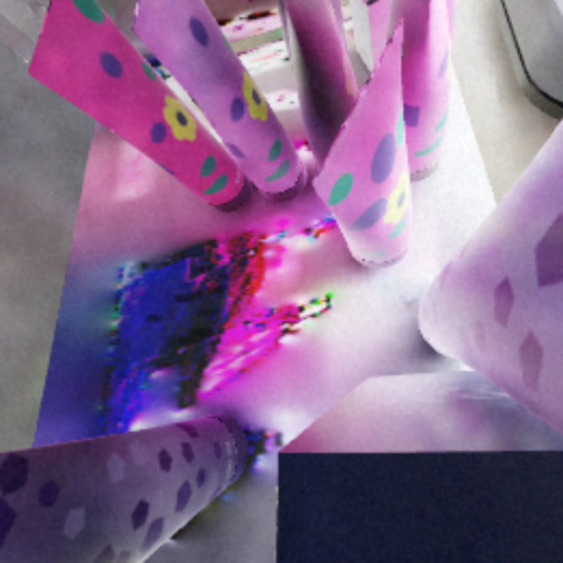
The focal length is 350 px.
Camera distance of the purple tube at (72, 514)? The depth of the purple tube at (72, 514) is 15.7 cm.
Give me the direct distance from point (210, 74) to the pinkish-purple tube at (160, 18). Between point (210, 74) and the pinkish-purple tube at (160, 18), the distance is 3.7 cm.
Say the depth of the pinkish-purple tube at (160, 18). Looking through the camera, the pinkish-purple tube at (160, 18) is about 12.7 cm away.
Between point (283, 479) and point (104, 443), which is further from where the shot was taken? Of point (104, 443) and point (283, 479), the one sitting further away is point (104, 443).
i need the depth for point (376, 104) From the viewpoint of this photo, point (376, 104) is 12.8 cm away.
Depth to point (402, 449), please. Point (402, 449) has a depth from the camera of 6.8 cm.
